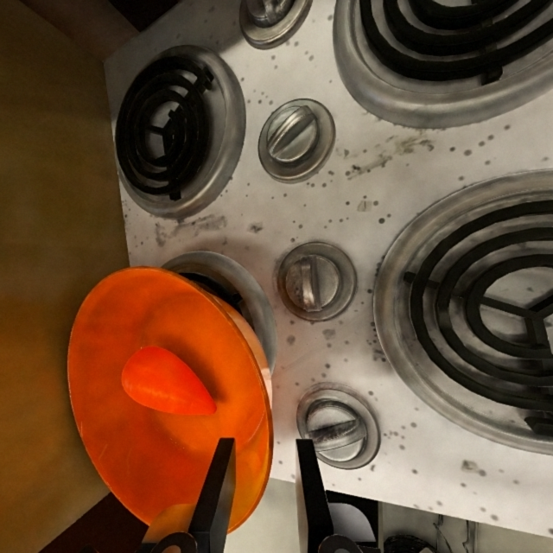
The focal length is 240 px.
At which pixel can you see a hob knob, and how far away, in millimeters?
[295, 124], 142 millimeters

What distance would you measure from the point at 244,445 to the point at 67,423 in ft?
0.424

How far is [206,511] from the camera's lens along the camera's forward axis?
6.8cm

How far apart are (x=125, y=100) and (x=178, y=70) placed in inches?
2.02

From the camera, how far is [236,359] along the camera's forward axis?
163mm

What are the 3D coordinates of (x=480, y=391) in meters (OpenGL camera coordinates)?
(0.096, -0.054, -0.112)

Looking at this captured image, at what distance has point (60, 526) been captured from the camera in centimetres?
16.0

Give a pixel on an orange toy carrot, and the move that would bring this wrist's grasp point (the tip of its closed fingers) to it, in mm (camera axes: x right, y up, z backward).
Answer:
(148, 378), offset (-78, 13, -53)

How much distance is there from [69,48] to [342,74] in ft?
0.794

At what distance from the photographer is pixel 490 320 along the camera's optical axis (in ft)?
0.390

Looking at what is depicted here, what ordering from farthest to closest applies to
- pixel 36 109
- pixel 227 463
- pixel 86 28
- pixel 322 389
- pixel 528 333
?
pixel 86 28
pixel 36 109
pixel 322 389
pixel 528 333
pixel 227 463

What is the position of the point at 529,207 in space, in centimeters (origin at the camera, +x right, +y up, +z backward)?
(11.0, 3.0, -10.3)

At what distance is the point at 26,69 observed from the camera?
0.583ft

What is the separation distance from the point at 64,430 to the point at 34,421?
2.1 cm

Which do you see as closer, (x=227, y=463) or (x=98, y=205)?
(x=227, y=463)

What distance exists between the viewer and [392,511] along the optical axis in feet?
2.214

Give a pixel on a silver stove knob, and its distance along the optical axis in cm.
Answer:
(325, 419), 15.0 cm

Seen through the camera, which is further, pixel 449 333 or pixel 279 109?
pixel 279 109

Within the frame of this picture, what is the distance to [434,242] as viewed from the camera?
12.7cm

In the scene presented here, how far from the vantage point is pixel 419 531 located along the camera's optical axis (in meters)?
0.650
